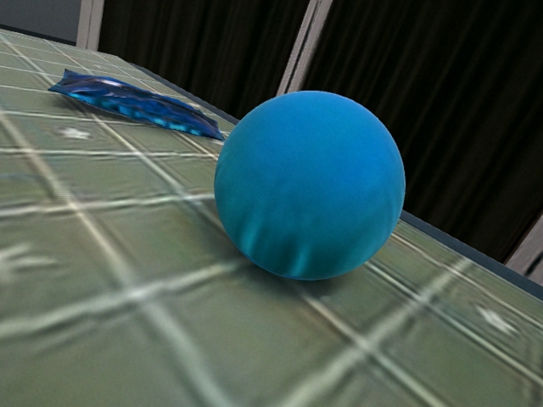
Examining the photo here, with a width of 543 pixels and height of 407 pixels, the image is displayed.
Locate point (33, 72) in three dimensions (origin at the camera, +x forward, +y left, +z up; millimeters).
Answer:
(257, 175, 96)

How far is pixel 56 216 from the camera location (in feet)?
0.370

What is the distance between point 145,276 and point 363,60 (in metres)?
0.663

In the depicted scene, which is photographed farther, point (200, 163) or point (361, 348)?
point (200, 163)

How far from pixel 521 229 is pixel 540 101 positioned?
17.4cm

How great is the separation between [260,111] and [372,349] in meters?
0.080

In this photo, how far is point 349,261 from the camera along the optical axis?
0.110 meters

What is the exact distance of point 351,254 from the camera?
10.7 centimetres

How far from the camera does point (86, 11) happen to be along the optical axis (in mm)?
793

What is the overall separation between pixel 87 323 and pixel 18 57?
0.298m

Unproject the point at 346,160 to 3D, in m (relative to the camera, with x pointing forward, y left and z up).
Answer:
(0.098, -0.020, 0.012)

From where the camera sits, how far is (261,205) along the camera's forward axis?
0.101m

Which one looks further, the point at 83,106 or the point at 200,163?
the point at 83,106

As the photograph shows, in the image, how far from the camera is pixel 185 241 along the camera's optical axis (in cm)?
12.6

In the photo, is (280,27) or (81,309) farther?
(280,27)

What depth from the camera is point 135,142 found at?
198mm

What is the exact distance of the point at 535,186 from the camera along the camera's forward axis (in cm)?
49.8
